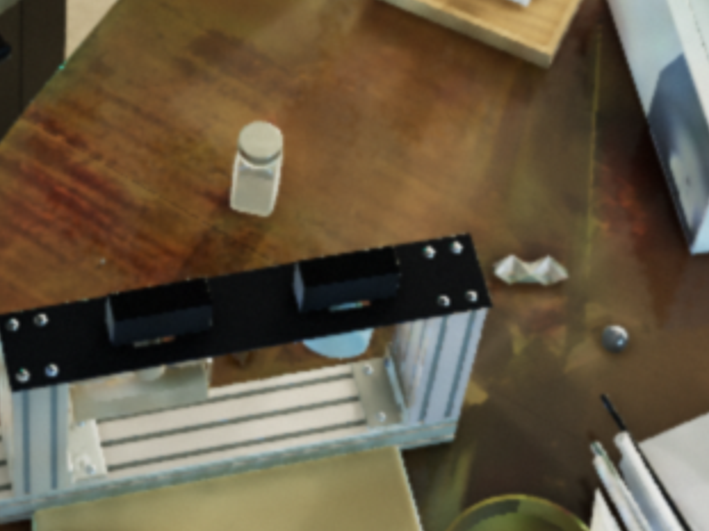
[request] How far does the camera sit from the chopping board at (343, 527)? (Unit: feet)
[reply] In this image, the depth of the chopping board at (343, 527) is roughly 8.9 ft.
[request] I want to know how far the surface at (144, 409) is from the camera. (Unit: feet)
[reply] In this image, the depth of the surface at (144, 409) is roughly 8.6 ft.
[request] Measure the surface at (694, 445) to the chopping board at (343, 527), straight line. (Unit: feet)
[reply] In the real scene, the surface at (694, 445) and the chopping board at (343, 527) are separated by 1.1 ft, point to point.
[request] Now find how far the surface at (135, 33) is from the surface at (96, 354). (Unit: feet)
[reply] The 3D distance between the surface at (96, 354) and the surface at (135, 33) comes to 1.9 ft.
